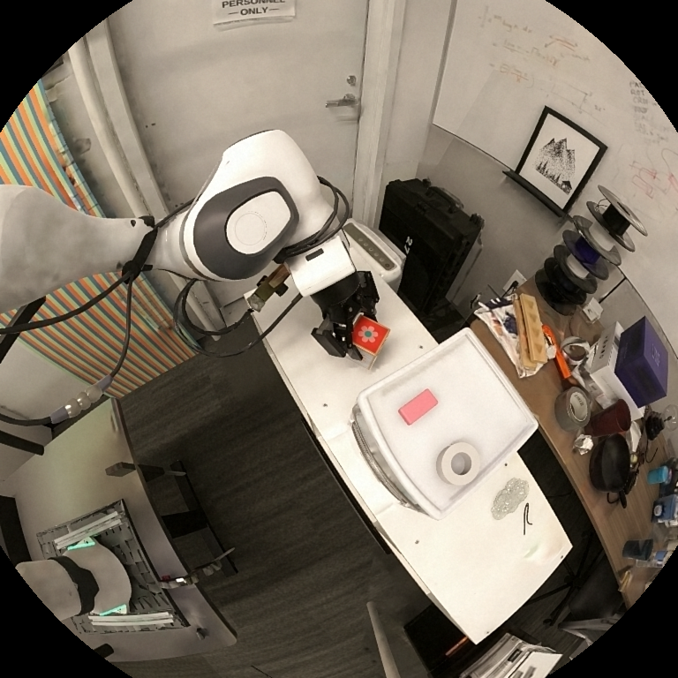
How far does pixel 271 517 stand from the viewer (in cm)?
101.4

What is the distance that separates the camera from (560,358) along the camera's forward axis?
597mm

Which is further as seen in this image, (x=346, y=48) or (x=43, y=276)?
(x=346, y=48)

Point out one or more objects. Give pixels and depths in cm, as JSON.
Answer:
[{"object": "white box", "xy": [601, 368], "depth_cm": 46.9}, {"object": "dark red cup", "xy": [600, 423], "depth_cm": 45.2}, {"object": "colourful toy cube", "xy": [362, 335], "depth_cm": 43.2}, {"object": "black pan", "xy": [611, 455], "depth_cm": 46.8}]

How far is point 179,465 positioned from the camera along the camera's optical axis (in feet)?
3.312

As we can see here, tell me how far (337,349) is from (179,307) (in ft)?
3.627

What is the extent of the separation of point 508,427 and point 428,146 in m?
1.373

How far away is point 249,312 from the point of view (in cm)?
36.2

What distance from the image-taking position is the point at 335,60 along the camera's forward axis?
0.663m

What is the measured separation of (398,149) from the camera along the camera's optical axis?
1.085 m

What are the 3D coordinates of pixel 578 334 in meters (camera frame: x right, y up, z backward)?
(0.798, 0.016, -0.664)

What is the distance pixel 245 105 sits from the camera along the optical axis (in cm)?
69.1

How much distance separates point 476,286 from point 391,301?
1003 mm

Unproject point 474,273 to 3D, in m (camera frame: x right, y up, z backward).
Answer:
(0.721, 0.350, -1.305)

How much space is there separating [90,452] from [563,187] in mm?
1607

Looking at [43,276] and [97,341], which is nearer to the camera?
[43,276]

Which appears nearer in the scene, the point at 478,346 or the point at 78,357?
the point at 478,346

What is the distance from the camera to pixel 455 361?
1.097 feet
